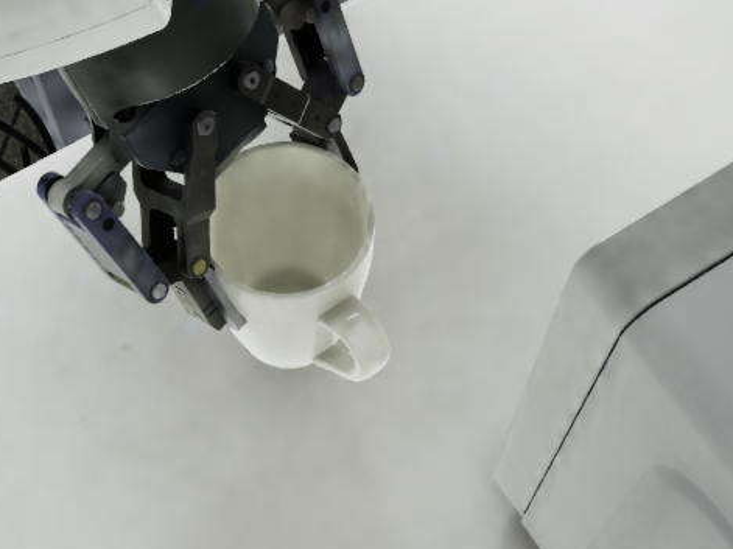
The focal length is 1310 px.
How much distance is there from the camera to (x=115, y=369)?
0.631 m

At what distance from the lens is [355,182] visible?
52.4cm

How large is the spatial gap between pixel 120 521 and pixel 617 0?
38.8 centimetres

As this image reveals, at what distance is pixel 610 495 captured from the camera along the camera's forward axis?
46.3 centimetres

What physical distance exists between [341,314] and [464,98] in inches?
8.82

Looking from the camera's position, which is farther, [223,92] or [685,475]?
[223,92]

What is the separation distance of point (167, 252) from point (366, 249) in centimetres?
7.7

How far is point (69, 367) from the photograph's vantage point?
0.630 meters

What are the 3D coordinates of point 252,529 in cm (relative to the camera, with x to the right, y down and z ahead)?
(-5.2, 11.7, 60.0)

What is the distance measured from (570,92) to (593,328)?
329 millimetres

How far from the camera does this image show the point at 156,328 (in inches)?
25.19

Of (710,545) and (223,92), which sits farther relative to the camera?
(223,92)

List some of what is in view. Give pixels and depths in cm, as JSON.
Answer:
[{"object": "white mug", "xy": [270, 210], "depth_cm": 57.0}]

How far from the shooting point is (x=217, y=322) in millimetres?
520

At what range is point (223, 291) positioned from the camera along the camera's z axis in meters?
0.512

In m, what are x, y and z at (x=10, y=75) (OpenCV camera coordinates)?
(-0.099, -0.056, 0.366)

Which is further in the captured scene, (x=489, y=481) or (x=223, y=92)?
(x=489, y=481)

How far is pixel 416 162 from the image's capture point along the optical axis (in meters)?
0.683
